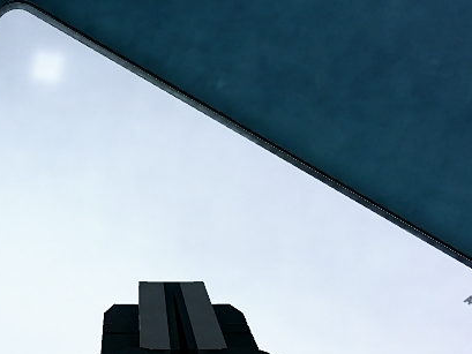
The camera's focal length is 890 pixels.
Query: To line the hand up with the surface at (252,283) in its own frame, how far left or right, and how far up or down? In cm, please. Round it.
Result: Right 6 centimetres / down 8 centimetres.
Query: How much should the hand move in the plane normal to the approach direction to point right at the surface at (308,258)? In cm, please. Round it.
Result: Right 8 centimetres / down 6 centimetres.
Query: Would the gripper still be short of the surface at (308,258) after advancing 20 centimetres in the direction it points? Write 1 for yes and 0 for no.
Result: 1
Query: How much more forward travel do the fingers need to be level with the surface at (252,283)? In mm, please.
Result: 240 millimetres.
